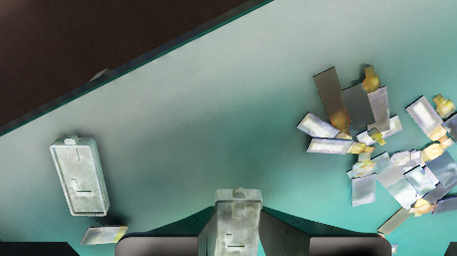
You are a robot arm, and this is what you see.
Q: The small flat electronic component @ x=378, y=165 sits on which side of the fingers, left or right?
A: It's right for the small flat electronic component @ x=378, y=165.
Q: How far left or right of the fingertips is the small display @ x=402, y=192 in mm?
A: Maybe 122 mm to the right.
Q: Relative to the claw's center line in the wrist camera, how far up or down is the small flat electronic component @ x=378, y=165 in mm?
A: Nudge it 15 mm up.
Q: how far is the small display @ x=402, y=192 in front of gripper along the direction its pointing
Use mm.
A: Around 44 mm to go.
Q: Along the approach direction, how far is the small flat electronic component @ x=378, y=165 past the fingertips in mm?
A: Approx. 38 mm.
